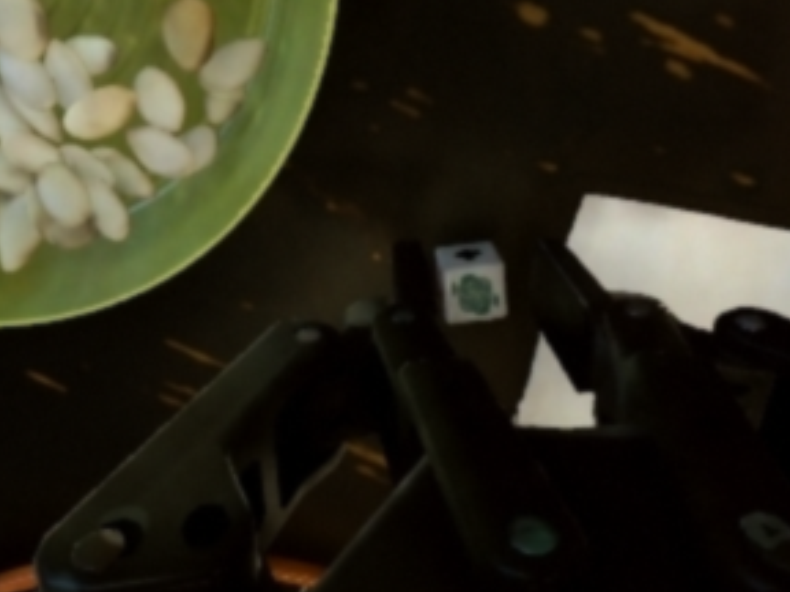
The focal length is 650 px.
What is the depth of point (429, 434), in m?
0.087
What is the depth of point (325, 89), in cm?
16.8
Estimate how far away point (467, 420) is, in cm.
8.8
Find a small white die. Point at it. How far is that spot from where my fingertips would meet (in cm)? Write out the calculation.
Where the fingertips would meet: pixel (477, 274), depth ≈ 17.1 cm
Small white die: pixel (464, 264), depth ≈ 16.7 cm
Forward = object depth − fingertip depth = 16.7 − 17.1 = -0.4 cm
Right of the fingertips ≈ -0.4 cm
Down from the fingertips ≈ -0.3 cm
Total distance = √(forward² + right² + down²) = √((-0.4)² + (-0.4)² + (-0.3)²) = 0.6 cm
